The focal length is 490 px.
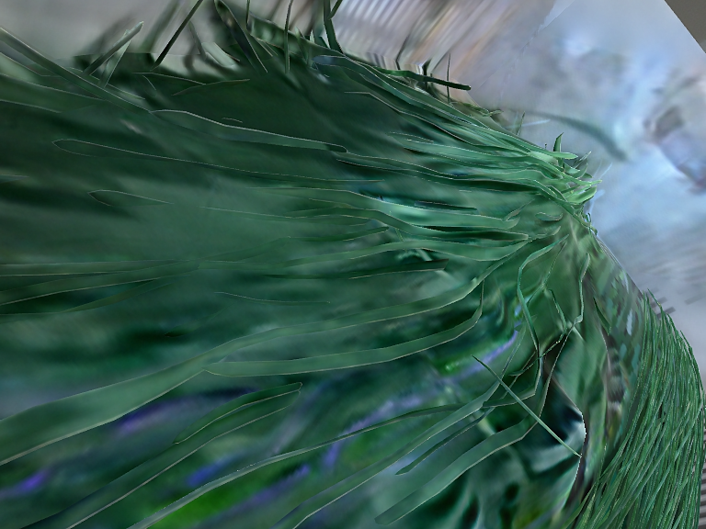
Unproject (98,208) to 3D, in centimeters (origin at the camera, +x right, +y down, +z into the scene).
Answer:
(-10.4, -2.3, 19.9)

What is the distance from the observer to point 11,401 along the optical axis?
14.6 centimetres

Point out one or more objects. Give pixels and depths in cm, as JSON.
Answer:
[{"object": "loose chive", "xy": [225, 479], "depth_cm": 15.0}]

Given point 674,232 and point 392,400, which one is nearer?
point 392,400

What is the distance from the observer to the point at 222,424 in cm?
16.5

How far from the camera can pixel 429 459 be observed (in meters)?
0.203

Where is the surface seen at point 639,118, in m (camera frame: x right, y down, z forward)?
(0.288, -0.147, 0.491)

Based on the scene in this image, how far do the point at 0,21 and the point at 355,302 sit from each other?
0.179 metres

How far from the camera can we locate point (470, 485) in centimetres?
20.8

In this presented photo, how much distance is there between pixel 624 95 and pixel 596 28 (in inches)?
2.88

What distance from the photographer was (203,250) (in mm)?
208

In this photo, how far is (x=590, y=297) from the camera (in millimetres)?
373

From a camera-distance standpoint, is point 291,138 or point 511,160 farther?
point 511,160

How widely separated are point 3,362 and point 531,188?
34.7cm

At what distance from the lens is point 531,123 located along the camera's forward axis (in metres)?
0.533

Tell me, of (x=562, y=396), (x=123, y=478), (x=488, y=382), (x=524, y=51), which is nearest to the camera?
(x=123, y=478)

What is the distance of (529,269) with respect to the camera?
1.059ft

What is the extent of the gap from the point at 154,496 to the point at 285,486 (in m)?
0.042
